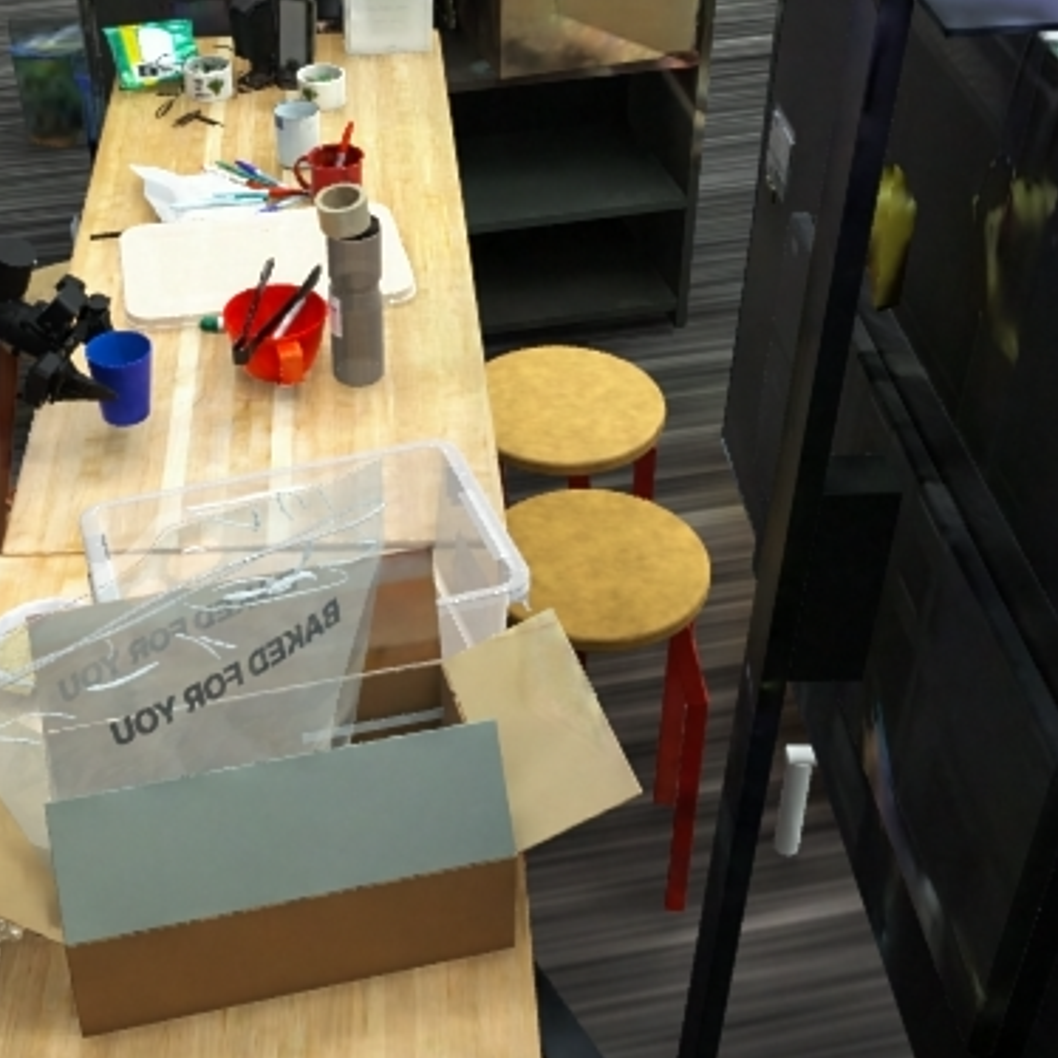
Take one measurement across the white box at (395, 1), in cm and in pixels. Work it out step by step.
True span ≈ 16.2 cm
Edges: (342, 4), (432, 0)
Apparent span = √((432 - 342)² + (4 - 0)²) = 90 px
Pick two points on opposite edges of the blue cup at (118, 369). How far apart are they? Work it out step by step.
True span ≈ 11.9 cm
Edges: (118, 330), (118, 426)
Apparent span = 426 - 330 = 96 px
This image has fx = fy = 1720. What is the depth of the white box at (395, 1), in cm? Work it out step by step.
Distance from the camera = focal length · true span / apparent span = 1720 · 16.2 / 90 = 309.6 cm
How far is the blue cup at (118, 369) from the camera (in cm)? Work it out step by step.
Distance from the camera = focal length · true span / apparent span = 1720 · 11.9 / 96 = 213.2 cm
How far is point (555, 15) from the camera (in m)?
3.615
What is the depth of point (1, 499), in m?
3.307
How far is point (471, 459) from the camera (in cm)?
212.0
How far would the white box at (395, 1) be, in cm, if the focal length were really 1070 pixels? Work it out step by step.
Distance from the camera = focal length · true span / apparent span = 1070 · 16.2 / 90 = 192.6 cm
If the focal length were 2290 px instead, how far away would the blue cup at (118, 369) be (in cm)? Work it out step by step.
Distance from the camera = focal length · true span / apparent span = 2290 · 11.9 / 96 = 283.9 cm
